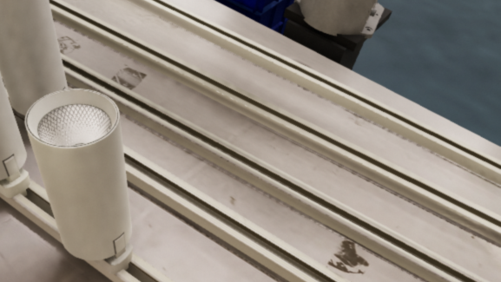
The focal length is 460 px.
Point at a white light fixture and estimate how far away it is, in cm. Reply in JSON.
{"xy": [81, 194], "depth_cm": 39.9}
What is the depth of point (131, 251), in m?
0.51
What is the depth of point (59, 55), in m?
0.57
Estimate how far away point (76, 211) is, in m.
0.42
